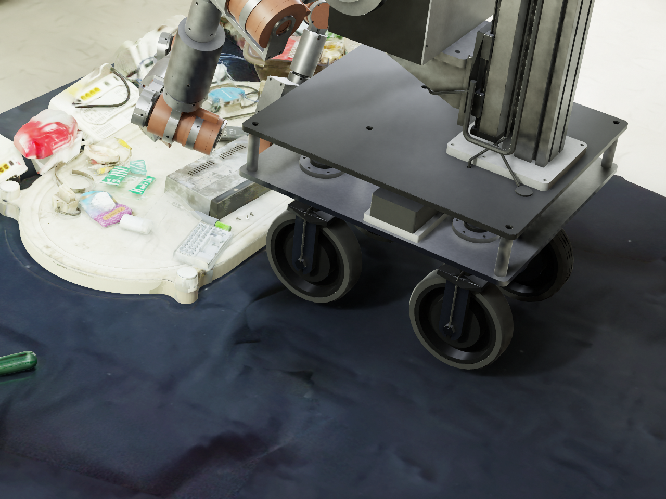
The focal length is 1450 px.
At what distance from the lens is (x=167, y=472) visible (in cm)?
229.9

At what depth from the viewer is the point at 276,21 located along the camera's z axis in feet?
6.573

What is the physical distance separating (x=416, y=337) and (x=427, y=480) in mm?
374

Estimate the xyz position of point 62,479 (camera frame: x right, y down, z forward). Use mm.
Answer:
(-424, 361, 2264)

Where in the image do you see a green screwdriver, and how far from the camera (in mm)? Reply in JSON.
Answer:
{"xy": [10, 365], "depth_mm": 2442}

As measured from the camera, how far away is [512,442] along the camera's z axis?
2433 millimetres

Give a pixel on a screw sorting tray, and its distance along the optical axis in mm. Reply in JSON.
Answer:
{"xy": [188, 247], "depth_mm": 2724}

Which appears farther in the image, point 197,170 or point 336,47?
point 336,47

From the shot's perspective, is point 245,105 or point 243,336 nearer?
point 243,336

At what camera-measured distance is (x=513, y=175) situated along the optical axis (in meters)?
2.361

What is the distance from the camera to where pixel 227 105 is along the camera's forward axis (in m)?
3.180

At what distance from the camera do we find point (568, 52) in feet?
7.457

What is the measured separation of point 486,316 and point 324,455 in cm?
37.7

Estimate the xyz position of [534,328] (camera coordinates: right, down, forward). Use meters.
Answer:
(0.376, 0.147, 2.703)

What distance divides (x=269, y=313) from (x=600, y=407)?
2.034ft

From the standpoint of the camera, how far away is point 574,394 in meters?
2.554

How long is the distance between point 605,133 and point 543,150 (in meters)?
0.212

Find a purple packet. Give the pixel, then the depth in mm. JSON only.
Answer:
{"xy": [99, 207], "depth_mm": 2819}

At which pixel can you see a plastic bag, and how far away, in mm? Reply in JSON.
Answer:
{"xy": [128, 181], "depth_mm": 2920}

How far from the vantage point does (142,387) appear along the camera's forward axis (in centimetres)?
246.2

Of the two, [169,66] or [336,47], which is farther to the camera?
[336,47]
